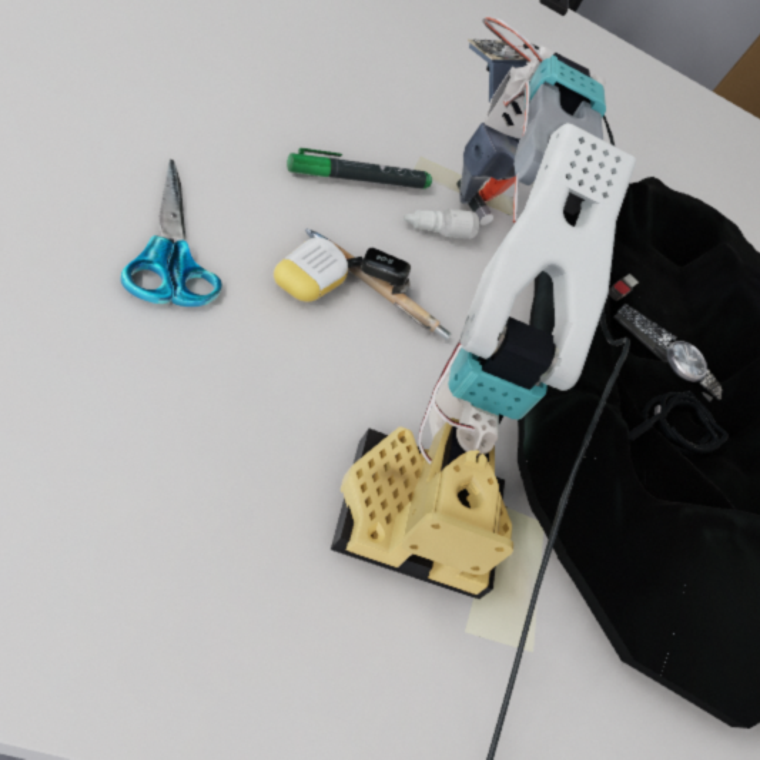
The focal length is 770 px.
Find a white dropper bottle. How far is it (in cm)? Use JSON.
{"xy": [451, 227], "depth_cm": 64.7}
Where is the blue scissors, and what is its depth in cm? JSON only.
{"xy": [171, 210], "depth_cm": 53.8}
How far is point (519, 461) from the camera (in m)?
0.539
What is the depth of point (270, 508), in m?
0.452
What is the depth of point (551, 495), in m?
0.510
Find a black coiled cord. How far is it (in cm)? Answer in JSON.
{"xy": [699, 445], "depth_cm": 61.9}
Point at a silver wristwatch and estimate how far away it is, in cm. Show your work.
Pixel: (673, 352)
Edge pixels: (623, 305), (721, 391)
Span in pixels = sqrt((721 - 623)^2 + (391 - 305)^2) = 130 px
Real span: about 11.3 cm
Distance = focal length * real span / span in pixels = 770 * 11.3 / 130 = 66.9 cm
